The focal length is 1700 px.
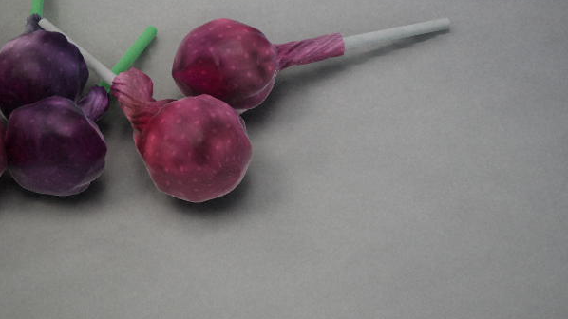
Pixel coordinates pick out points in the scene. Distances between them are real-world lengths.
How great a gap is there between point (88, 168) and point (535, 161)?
11.5cm

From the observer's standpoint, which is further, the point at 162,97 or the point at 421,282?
the point at 162,97

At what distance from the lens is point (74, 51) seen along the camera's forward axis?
0.44 meters

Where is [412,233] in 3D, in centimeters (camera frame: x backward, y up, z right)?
(-42.0, -1.8, 3.2)

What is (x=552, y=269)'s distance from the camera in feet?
1.35

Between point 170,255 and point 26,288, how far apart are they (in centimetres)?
3.5

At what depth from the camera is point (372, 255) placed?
413 mm

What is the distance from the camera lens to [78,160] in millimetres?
411

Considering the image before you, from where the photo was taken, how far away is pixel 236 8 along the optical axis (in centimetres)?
48.5

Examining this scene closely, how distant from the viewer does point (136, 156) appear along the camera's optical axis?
0.44 meters

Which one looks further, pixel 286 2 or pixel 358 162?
pixel 286 2

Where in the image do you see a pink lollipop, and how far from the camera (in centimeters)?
(183, 141), 40.9 centimeters

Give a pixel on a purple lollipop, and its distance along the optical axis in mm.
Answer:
(59,128), 409 mm

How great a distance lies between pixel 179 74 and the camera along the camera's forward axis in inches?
17.30

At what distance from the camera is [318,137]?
0.45 m

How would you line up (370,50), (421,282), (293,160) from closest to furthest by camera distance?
(421,282) → (293,160) → (370,50)

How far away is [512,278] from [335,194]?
0.165 ft

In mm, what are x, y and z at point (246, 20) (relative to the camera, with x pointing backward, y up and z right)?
(-481, 39, -11)

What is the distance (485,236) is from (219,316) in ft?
0.23
